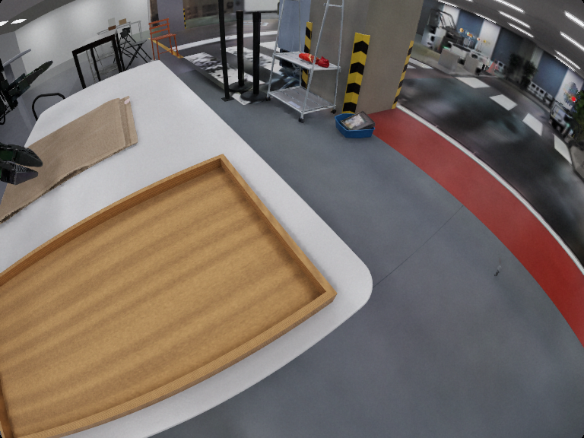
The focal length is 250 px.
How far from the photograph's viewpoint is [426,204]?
1487mm

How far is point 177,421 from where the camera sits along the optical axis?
0.537 ft

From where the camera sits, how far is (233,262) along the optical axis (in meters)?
0.269

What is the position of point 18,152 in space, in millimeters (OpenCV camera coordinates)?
(-525, -128, 259)

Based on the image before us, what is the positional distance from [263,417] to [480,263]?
56.38 inches

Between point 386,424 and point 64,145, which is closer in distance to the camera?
point 64,145

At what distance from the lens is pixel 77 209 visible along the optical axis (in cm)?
31.0

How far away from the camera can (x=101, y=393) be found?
15.8 cm

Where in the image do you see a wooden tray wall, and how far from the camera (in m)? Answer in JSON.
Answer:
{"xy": [254, 347], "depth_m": 0.198}

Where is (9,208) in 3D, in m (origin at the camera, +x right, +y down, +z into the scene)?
(-0.605, -0.022, 0.286)

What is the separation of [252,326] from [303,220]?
0.150m

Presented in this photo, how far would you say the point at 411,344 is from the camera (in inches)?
36.62

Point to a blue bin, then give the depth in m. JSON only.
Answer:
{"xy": [343, 130], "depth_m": 1.872}

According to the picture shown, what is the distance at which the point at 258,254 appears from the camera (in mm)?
277

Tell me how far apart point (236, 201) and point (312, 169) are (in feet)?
4.381

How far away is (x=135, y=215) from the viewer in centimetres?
30.1

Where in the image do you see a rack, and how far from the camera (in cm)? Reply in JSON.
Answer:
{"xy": [305, 102], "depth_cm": 186.6}

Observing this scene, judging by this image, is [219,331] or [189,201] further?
[189,201]

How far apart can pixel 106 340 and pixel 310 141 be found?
71.65 inches
